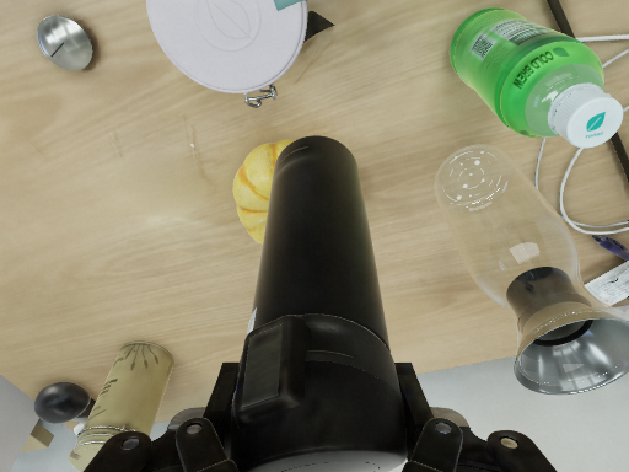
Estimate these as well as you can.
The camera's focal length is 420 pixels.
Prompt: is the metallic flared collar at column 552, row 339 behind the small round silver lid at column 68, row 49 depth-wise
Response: no

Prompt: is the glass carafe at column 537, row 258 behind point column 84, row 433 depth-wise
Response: no

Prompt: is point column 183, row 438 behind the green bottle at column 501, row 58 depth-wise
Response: no

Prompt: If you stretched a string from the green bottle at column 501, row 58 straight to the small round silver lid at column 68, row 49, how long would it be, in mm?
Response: 382 mm

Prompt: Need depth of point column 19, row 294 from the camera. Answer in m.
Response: 0.60 m

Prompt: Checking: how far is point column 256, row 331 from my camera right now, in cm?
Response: 16 cm

